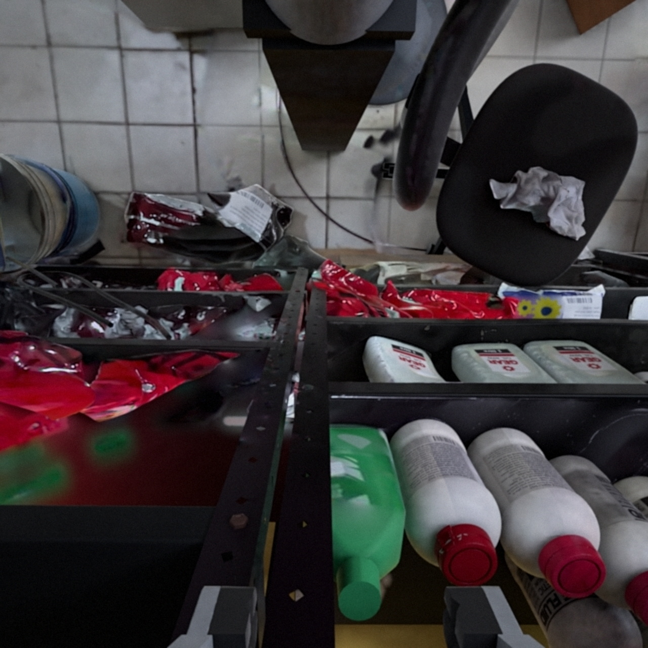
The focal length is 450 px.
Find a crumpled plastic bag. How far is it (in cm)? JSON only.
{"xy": [186, 238], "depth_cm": 143.8}
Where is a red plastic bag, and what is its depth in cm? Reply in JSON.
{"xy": [51, 388], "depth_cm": 60.4}
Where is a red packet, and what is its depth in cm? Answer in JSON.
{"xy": [117, 382], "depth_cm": 59.7}
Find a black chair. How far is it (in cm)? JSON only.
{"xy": [593, 143], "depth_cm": 99.8}
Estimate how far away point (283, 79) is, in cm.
59.1
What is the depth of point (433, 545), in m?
0.348
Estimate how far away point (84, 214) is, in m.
1.399
